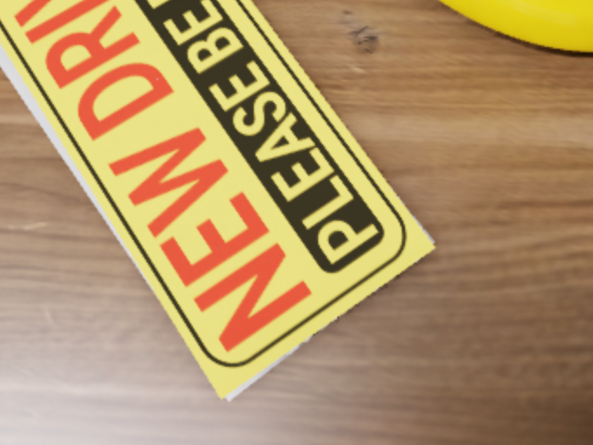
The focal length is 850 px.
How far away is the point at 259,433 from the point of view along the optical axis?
1.071 feet

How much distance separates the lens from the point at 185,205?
343 mm

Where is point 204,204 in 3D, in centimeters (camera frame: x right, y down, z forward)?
(-3.7, -0.8, 34.3)

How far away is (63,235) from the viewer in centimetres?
34.4

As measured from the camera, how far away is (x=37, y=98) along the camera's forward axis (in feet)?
1.16

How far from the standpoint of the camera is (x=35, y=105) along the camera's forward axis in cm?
35.6

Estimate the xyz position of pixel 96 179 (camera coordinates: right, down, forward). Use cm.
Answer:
(-8.1, -1.8, 34.6)

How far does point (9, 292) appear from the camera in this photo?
33.9cm

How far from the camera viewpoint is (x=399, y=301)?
33.7 cm

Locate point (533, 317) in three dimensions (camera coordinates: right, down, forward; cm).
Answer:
(9.2, 3.6, 33.6)

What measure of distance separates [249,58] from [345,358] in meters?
0.13

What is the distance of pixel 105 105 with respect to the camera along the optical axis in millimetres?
353

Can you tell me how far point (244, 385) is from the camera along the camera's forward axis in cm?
32.9
